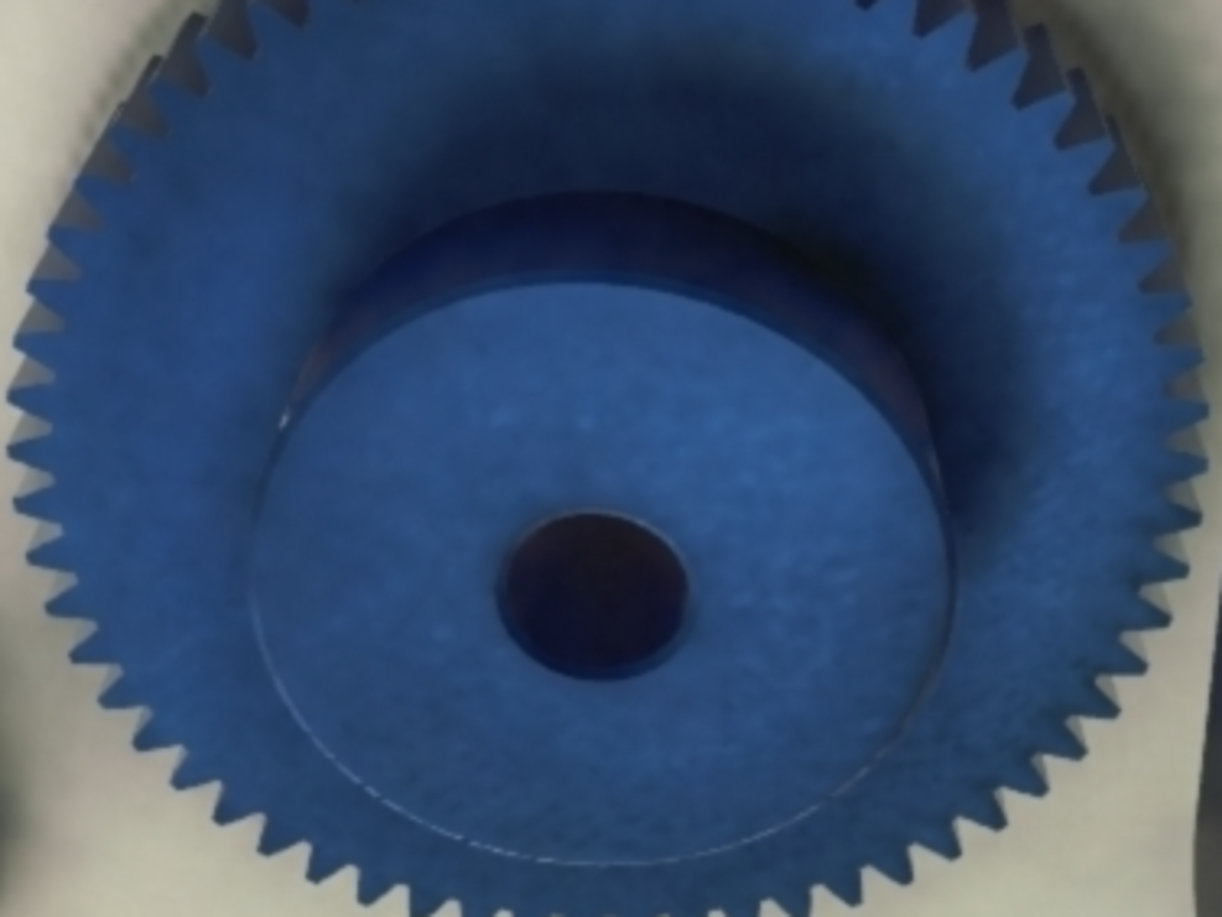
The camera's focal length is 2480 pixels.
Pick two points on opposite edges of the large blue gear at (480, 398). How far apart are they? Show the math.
True size ≈ 6.1 cm
Opposite edges: (7, 398), (1204, 398)
Size in pixels = 1204 - 7 = 1197 px
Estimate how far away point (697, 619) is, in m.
0.121
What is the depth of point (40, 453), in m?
0.128
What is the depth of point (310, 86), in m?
0.119
